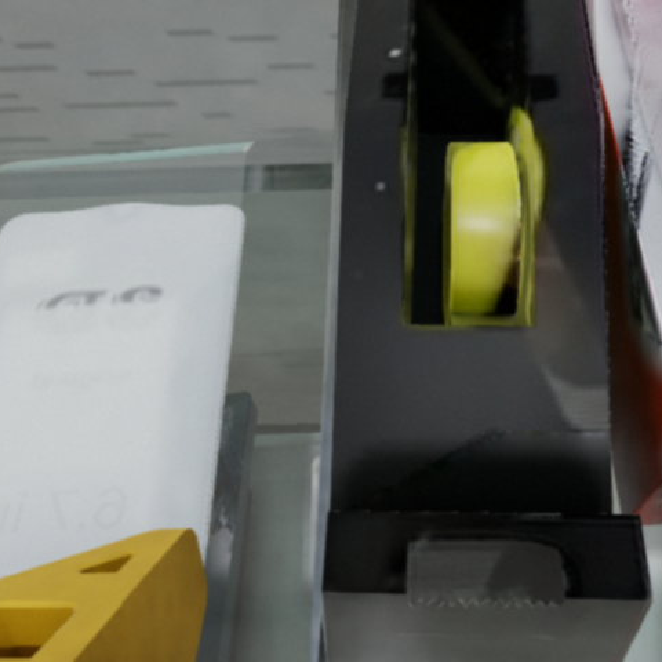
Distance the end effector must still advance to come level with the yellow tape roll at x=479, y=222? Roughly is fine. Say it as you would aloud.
five centimetres

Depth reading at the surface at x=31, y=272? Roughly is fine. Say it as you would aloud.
twenty centimetres

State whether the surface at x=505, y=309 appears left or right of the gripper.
right

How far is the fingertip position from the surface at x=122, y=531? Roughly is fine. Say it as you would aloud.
ten centimetres

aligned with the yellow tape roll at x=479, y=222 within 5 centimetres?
yes

